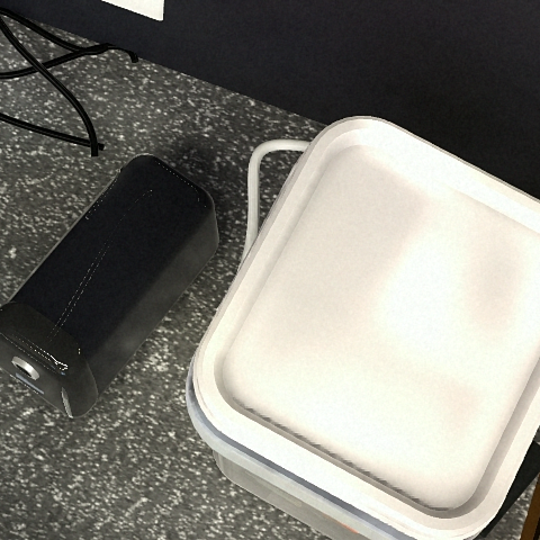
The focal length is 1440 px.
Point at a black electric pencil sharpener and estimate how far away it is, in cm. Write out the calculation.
Pixel: (153, 267)
Opposite edges: (23, 384), (187, 179)
Apparent size = √((187 − 23)² + (384 − 179)²) = 263 px
True size ≈ 17.6 cm
Distance from the camera = focal length × true size / apparent size = 1440 × 17.6 / 263 = 96.4 cm
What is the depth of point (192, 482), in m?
1.002
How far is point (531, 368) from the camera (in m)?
0.788
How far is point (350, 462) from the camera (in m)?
0.769
